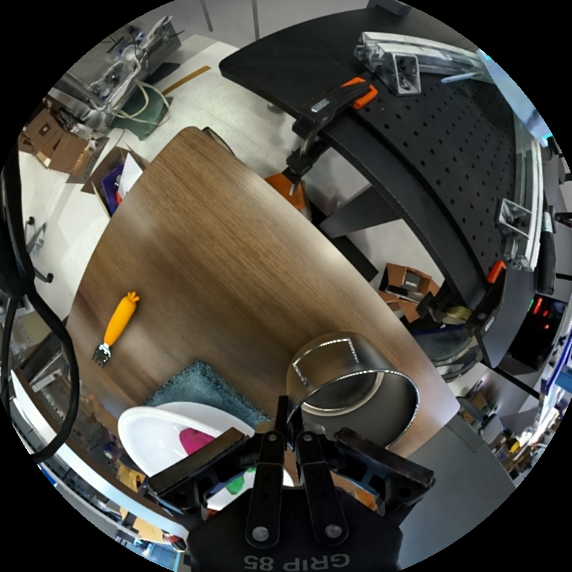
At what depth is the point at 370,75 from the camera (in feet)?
0.445

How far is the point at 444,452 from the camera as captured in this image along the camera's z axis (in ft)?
1.413

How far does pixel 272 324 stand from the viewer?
0.218 metres

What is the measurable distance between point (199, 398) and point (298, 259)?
0.190 m

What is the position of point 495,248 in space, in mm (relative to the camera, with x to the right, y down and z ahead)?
(263, -47, 169)

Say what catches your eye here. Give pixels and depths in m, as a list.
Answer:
- fork (116, 324): 0.197 m

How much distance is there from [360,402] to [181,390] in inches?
7.76

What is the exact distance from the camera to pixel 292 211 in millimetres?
201

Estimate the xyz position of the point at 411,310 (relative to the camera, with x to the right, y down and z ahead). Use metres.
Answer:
(0.528, 0.105, 0.778)

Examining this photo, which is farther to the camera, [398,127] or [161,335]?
[161,335]

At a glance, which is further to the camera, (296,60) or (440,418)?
(440,418)

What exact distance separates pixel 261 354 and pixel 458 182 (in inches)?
11.53

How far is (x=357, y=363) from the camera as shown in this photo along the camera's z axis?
0.113 meters

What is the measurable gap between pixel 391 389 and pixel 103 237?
0.359m

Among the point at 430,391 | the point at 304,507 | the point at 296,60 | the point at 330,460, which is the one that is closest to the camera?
the point at 304,507

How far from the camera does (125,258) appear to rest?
20.1 cm

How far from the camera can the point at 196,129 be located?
0.594 ft

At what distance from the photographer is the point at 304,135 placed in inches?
5.39
